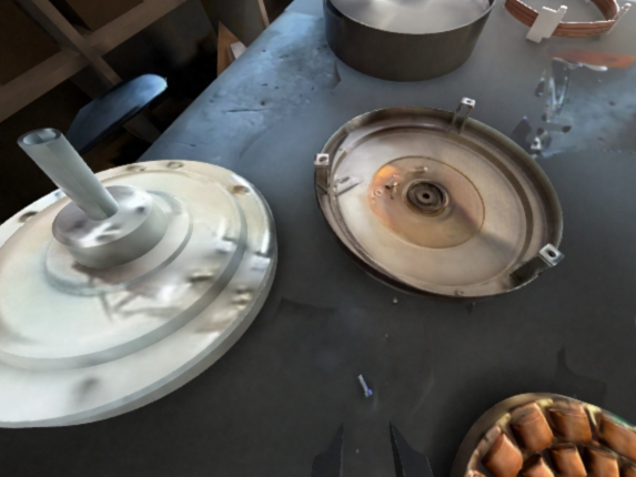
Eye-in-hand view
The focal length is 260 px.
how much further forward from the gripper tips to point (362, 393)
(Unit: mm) 39 mm
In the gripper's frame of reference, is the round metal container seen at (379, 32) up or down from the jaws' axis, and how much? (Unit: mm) 340 mm up
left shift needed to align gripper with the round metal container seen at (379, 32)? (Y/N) N
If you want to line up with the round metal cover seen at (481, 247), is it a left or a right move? right
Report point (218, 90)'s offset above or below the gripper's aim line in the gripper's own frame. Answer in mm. 301 mm up
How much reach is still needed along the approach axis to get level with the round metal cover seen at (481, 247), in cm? 5.0 cm
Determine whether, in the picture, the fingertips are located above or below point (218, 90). below
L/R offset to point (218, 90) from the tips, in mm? 181 mm left
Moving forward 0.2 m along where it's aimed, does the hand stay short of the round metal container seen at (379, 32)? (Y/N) N
